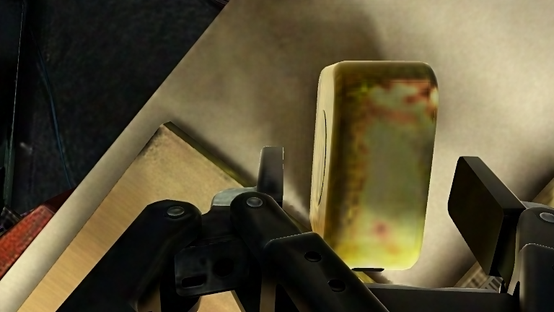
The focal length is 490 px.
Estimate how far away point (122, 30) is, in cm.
110.2
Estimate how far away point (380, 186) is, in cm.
15.5
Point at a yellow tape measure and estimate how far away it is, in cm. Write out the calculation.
Pixel: (371, 191)
Edge pixels: (366, 271), (380, 60)
Apparent size = √((380 - 366)² + (271 - 60)²) = 211 px
Physical size ≈ 6.9 cm
Depth = focal length · physical size / apparent size = 490 · 6.9 / 211 = 16.0 cm
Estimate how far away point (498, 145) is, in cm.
22.3
